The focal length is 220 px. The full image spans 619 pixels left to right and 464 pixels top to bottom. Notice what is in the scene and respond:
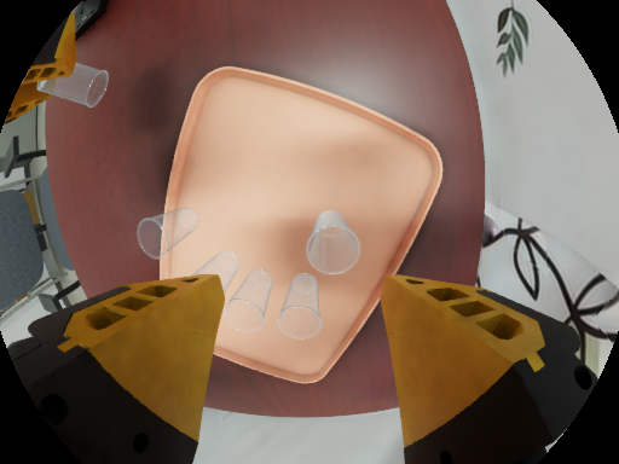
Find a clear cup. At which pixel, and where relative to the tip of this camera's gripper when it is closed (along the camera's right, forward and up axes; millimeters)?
[329,228], offset (20, 97, 24)

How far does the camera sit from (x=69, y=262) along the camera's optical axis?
1.864 feet

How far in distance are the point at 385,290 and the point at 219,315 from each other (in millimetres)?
66

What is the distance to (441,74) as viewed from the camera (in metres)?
0.14

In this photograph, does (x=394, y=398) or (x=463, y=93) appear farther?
(x=394, y=398)

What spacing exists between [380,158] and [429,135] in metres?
0.05

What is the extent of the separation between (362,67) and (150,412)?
8.70 inches

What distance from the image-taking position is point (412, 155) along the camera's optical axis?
0.16 meters

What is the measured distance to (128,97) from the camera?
150 millimetres

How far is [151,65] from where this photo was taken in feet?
0.46

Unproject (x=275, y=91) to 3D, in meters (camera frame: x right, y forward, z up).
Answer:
(-0.027, 0.149, 0.110)

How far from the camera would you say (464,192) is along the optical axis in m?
0.17

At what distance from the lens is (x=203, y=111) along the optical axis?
15.5cm

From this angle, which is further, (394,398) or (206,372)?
(394,398)

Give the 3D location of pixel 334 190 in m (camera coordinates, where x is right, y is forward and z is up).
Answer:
(0.019, 0.172, 0.033)

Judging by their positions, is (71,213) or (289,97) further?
(71,213)

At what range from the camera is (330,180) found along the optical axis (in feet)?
0.56

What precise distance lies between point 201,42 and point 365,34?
14.5 cm
